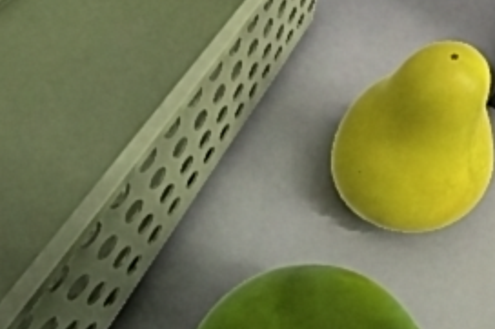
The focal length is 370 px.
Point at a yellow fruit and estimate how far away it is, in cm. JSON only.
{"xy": [430, 111], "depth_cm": 13.0}
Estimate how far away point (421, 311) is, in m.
0.174
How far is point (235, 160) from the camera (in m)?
0.207
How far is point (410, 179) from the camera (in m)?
0.146
